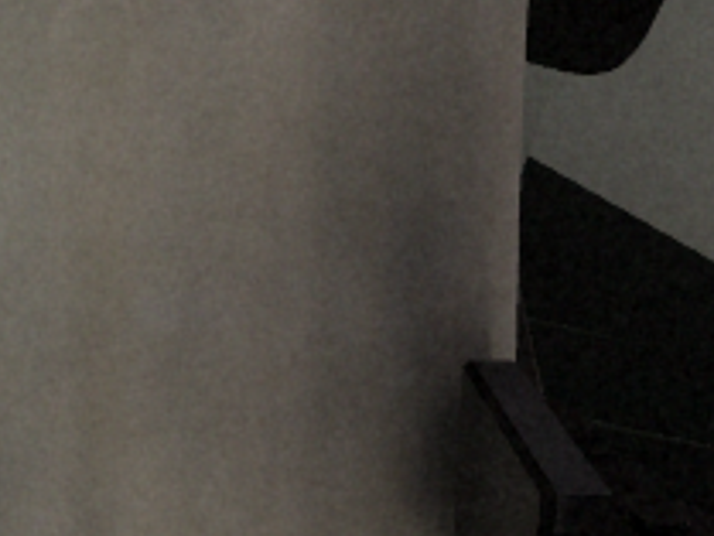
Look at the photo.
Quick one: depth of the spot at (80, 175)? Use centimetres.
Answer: 11.3 centimetres
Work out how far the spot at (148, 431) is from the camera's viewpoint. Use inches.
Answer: 4.7 inches
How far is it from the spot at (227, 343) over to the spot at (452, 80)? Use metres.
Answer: 0.039 metres
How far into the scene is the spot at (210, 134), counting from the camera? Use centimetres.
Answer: 11.4 centimetres
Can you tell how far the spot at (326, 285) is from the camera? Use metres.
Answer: 0.124 metres
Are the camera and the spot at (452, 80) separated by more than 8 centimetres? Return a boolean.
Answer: true
